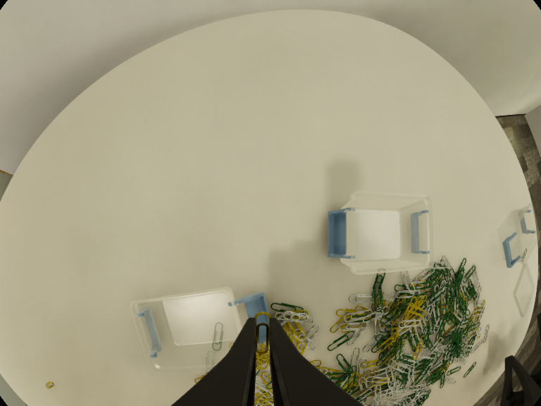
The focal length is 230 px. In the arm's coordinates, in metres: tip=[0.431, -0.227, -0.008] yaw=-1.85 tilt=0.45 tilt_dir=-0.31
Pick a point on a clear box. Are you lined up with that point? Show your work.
Clear box: at (515, 231)
Spot straight below the gripper: (260, 296)
Error right in the picture ~ 0.316 m
Error up in the picture ~ 0.032 m
Picture right, in the arm's axes = (cos(yaw), sin(yaw)) = (cos(-1.85), sin(-1.85)) = (-0.276, -0.961)
Picture up, in the arm's axes = (-sin(yaw), cos(yaw)) = (0.961, -0.276)
Move = error right * picture right + error up * picture up = 0.316 * (-0.276, -0.961) + 0.032 * (0.961, -0.276) = (-0.056, -0.313) m
New position = tip + move = (0.431, -0.227) + (-0.056, -0.313) = (0.375, -0.540) m
Length of the move = sqrt((-0.056)**2 + (-0.313)**2) = 0.318 m
Lined up (within 0.02 m)? 0.318 >= 0.02, so no
